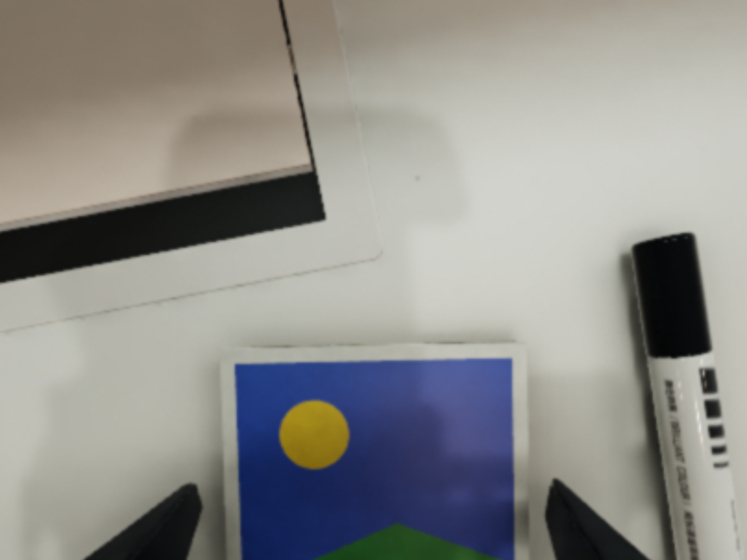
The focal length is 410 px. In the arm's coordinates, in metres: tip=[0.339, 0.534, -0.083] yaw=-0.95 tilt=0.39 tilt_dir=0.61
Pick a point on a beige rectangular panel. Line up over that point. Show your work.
Beige rectangular panel: at (178, 19)
Spot straight below the gripper: (376, 497)
Error right in the image: about -0.053 m
Error up in the image: about 0.129 m
Image right, in the arm's axes = (cos(yaw), sin(yaw)) = (cos(-0.95), sin(-0.95)) = (0.582, -0.813)
Image up, in the arm's axes = (-sin(yaw), cos(yaw)) = (0.813, 0.582)
Move = error right * image right + error up * image up = -0.053 * (0.582, -0.813) + 0.129 * (0.813, 0.582) = (0.074, 0.118) m
New position = tip + move = (0.339, 0.534) + (0.074, 0.118) = (0.413, 0.652) m
Distance to move = sqrt(0.074^2 + 0.118^2) = 0.139 m
Lined up already (within 0.02 m)? 0.139 >= 0.02, so no
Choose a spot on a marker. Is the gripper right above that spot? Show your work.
Marker: at (675, 387)
Spot straight below the gripper: (376, 497)
Error right in the image: about 0.077 m
Error up in the image: about 0.029 m
Image right, in the arm's axes = (cos(yaw), sin(yaw)) = (cos(-0.95), sin(-0.95)) = (0.582, -0.813)
Image up, in the arm's axes = (-sin(yaw), cos(yaw)) = (0.813, 0.582)
Move = error right * image right + error up * image up = 0.077 * (0.582, -0.813) + 0.029 * (0.813, 0.582) = (0.068, -0.046) m
New position = tip + move = (0.339, 0.534) + (0.068, -0.046) = (0.407, 0.488) m
Distance to move = sqrt(0.068^2 + (-0.046)^2) = 0.082 m
Lined up (within 0.02 m)? 0.082 >= 0.02, so no
